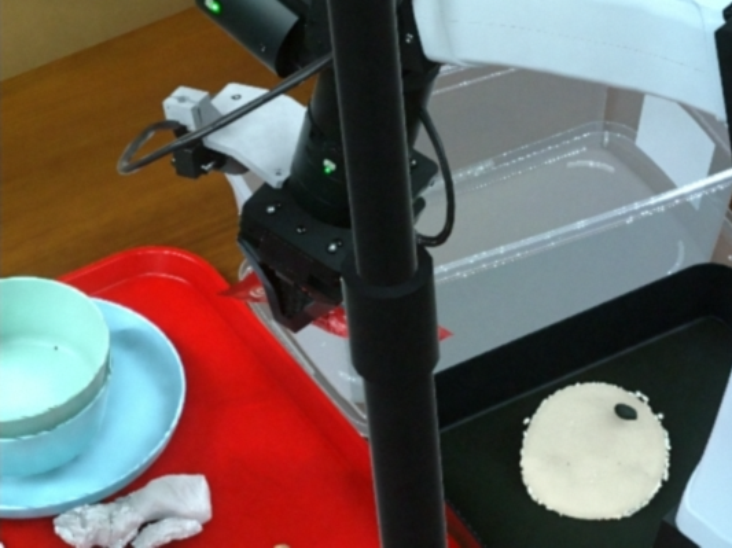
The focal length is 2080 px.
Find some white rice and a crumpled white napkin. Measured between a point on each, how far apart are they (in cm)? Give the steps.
White rice: pixel (584, 423), depth ≈ 127.7 cm
Crumpled white napkin: pixel (186, 510), depth ≈ 122.4 cm
Offset in the image plane ≈ 24.2 cm
Depth offset = 127.7 - 122.4 = 5.3 cm
Straight-line distance = √(offset in the image plane² + depth offset²) = √(24.2² + 5.3²) = 24.8 cm
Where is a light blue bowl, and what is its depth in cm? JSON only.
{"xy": [65, 442], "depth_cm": 124.8}
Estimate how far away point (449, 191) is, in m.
1.02
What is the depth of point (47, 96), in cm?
156.5
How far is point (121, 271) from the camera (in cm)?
140.0
